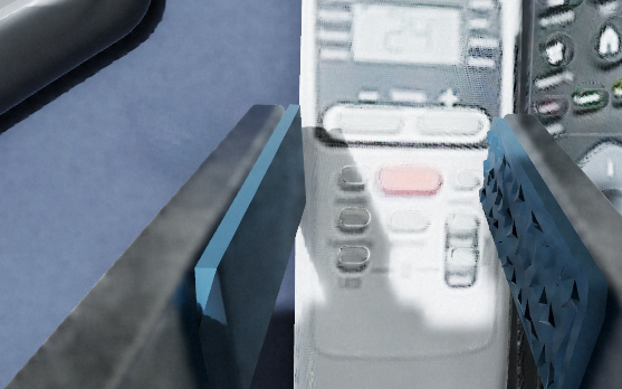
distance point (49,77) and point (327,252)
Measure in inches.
3.0 in.

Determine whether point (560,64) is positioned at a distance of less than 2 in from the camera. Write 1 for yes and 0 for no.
0

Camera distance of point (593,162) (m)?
0.106 m.

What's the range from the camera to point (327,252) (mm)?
115 mm.

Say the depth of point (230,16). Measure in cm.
13.7 cm.

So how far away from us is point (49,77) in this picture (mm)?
133 mm.

